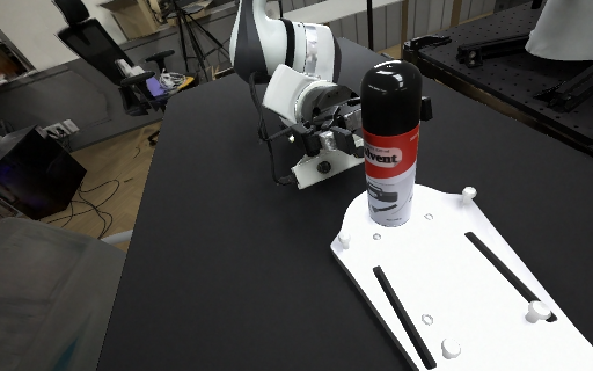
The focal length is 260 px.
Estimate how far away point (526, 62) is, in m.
0.553
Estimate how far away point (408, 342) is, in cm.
23.7
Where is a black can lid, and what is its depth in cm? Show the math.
Location: (387, 91)
Opposite edges: (391, 60), (391, 136)
Span in the image = 136 - 60 = 76 px
Actual span: about 6.3 cm
Distance = focal length * actual span / span in the image = 260 * 6.3 / 76 = 21.6 cm
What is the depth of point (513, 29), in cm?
67.3
